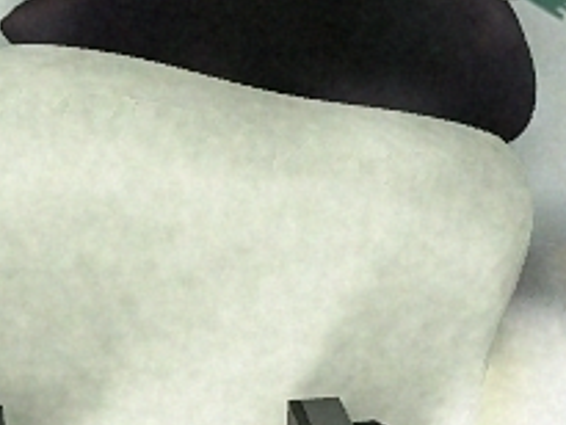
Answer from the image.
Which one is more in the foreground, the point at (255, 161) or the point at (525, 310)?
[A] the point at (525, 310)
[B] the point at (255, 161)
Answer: B
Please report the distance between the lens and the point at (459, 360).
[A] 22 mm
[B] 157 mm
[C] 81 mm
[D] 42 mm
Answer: B
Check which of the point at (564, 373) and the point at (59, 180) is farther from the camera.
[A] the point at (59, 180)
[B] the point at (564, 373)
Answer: B
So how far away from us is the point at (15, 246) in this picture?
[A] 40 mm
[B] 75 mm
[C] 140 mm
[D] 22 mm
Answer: C
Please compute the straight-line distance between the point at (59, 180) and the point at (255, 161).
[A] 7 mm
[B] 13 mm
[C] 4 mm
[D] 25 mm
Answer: D
